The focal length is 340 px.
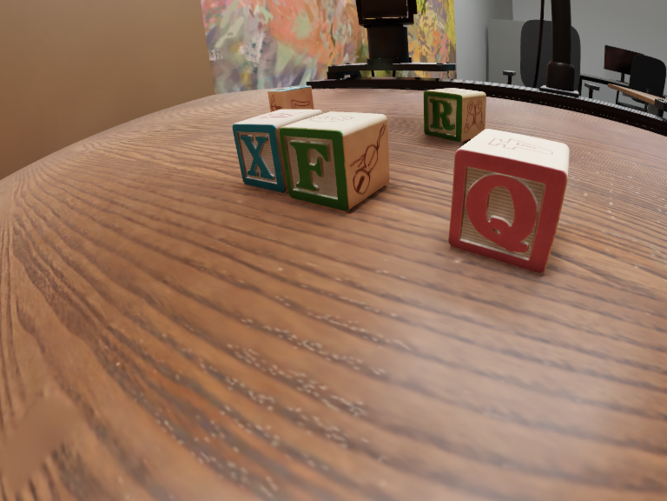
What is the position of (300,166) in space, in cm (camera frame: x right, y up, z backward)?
(-1.2, 3.1, -12.3)

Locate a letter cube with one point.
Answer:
(465,118)

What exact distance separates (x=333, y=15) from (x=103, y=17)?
88.5 centimetres

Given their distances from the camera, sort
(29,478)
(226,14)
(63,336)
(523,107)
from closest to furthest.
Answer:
1. (29,478)
2. (63,336)
3. (523,107)
4. (226,14)

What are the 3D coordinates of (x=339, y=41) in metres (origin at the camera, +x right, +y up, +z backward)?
(0.023, 0.836, -1.174)

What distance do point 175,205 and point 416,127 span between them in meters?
0.17

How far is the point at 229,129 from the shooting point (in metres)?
0.30

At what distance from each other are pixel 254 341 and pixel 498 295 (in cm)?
5.9

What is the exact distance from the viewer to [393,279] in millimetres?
86

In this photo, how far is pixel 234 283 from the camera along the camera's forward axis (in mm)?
91

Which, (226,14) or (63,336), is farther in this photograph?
(226,14)

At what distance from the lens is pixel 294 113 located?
0.14m

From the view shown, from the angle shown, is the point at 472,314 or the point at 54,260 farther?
the point at 54,260

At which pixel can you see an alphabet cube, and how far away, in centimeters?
(338, 150), 10.8 centimeters

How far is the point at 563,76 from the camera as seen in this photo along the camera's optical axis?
0.32 m

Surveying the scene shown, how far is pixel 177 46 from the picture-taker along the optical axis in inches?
26.93

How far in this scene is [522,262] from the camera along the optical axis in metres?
0.08

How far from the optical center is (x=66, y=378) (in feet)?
0.20

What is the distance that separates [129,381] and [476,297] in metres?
0.08
